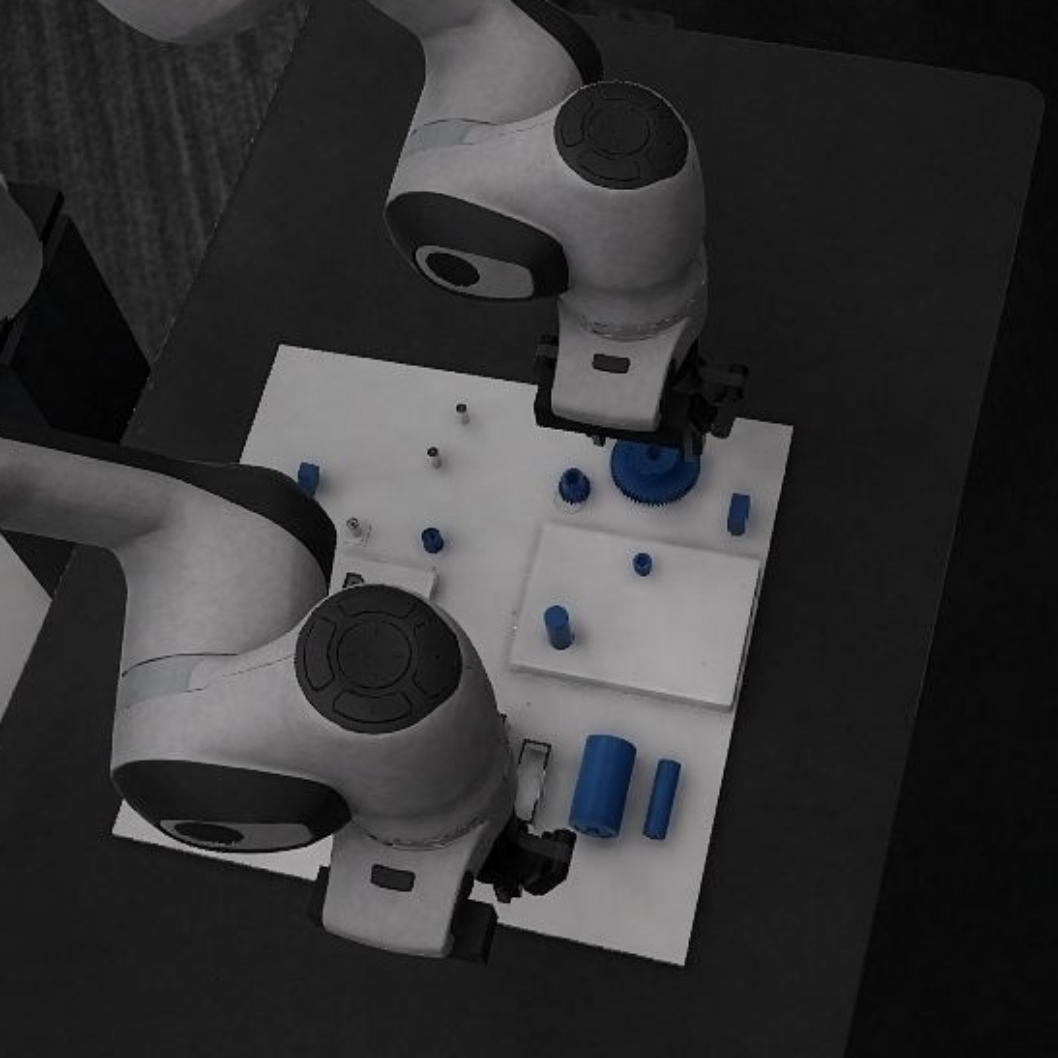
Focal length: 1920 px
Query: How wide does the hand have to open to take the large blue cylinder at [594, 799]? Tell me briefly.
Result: Close to 0.03 meters.
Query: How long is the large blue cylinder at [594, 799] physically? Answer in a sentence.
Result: It measures roughly 0.06 meters.
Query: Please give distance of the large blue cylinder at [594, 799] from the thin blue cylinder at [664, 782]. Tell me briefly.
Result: About 0.05 meters apart.
